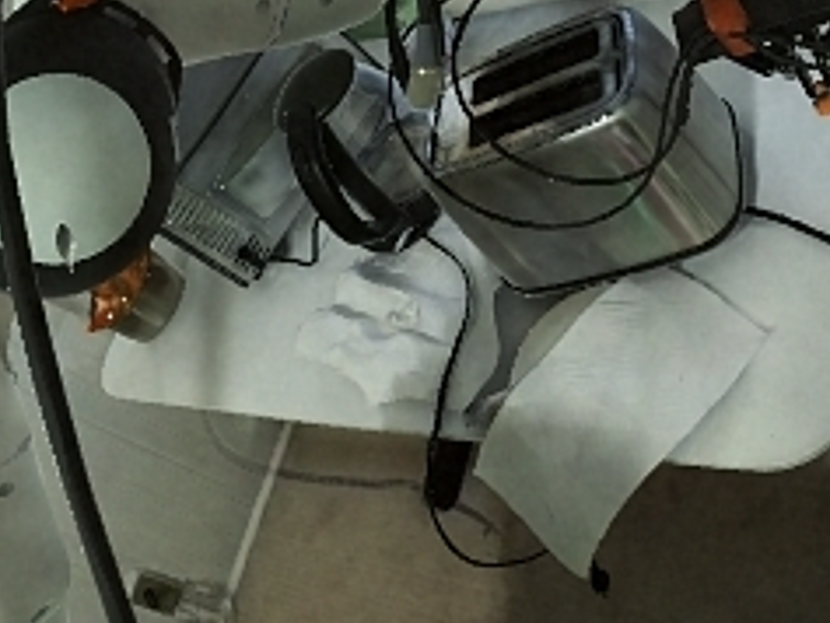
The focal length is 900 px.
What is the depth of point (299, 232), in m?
1.225
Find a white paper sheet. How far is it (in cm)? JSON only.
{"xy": [667, 330], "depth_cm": 70.9}
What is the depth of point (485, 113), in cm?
74.4
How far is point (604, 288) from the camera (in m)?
0.783
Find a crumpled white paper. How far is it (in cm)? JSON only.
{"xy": [365, 288], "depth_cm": 100.6}
